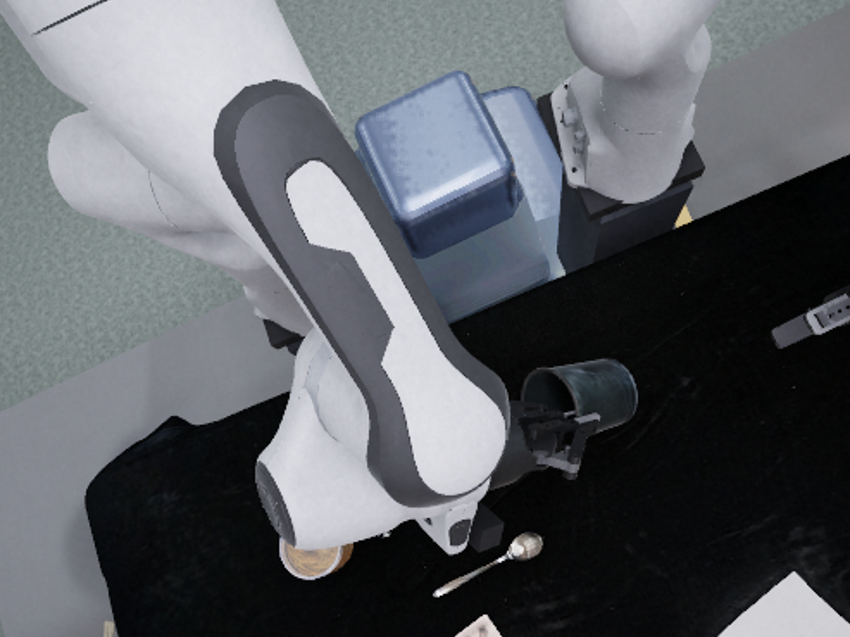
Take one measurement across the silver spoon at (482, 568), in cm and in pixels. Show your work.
Real size ~ 16.1 cm
Edge pixels: (434, 592), (541, 539)
Apparent size = sqrt((541 - 434)**2 + (592 - 539)**2) = 119 px
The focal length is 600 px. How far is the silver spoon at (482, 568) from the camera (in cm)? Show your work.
Depth = focal length * real size / apparent size = 600 * 16.1 / 119 = 81.2 cm
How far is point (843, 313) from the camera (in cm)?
51.9
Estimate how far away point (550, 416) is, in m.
0.608
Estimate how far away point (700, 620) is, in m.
0.769
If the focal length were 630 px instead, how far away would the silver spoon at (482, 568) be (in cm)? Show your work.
Depth = focal length * real size / apparent size = 630 * 16.1 / 119 = 85.2 cm
